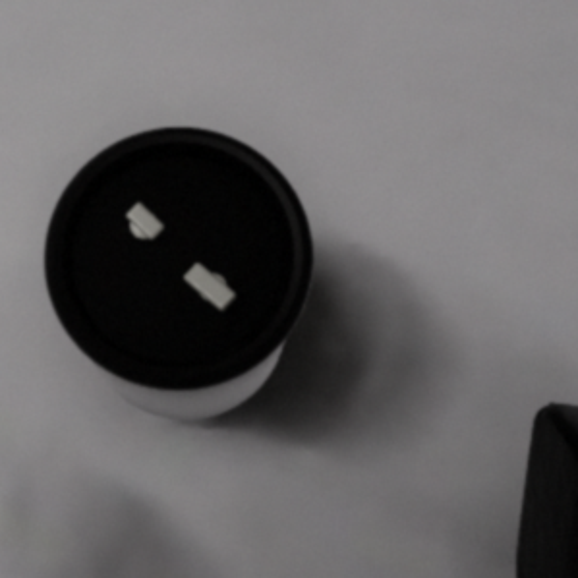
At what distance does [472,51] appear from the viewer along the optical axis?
0.604ft

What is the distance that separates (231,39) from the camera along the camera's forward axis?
0.182m

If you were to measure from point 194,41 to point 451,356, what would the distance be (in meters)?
0.059

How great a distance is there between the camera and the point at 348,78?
0.598ft

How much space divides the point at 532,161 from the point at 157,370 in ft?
0.252

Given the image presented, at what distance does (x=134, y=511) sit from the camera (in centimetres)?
16.9

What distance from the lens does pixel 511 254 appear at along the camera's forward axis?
0.179 meters

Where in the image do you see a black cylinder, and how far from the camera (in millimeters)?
[231,279], 132 millimeters

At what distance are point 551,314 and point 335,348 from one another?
0.031m

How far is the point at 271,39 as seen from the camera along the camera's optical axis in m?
0.183

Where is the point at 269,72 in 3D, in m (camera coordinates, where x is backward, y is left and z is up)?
(-0.182, 0.003, 0.032)

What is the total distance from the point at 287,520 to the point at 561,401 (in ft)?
0.135

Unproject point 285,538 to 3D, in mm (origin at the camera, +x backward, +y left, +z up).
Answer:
(-169, 1, -34)

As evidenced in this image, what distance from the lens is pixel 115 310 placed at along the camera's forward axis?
0.131m

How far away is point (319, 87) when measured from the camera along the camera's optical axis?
0.182 metres
